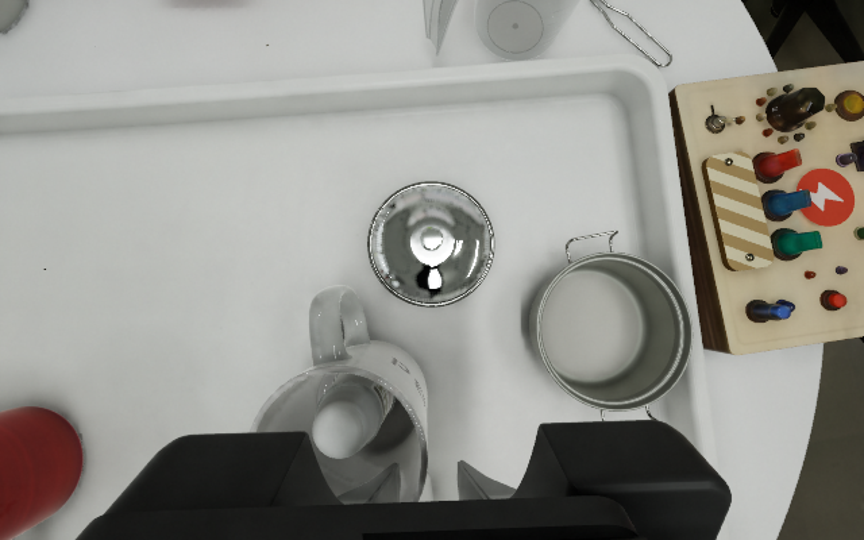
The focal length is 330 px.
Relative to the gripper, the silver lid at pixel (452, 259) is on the right.
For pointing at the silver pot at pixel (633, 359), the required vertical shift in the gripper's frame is down.
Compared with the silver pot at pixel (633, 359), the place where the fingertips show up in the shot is lower.
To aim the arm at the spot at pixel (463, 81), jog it 2.8cm to the right and 17.4cm up.
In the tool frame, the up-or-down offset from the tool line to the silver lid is 5.4cm up.
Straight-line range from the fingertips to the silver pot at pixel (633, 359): 18.1cm.
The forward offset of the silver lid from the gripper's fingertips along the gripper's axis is 12.2cm.
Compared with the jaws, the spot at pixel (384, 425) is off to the left.
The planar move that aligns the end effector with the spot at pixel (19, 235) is 30.2cm to the left and 6.8cm up.
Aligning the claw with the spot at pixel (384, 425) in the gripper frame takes 3.0cm to the left and 5.3cm down.
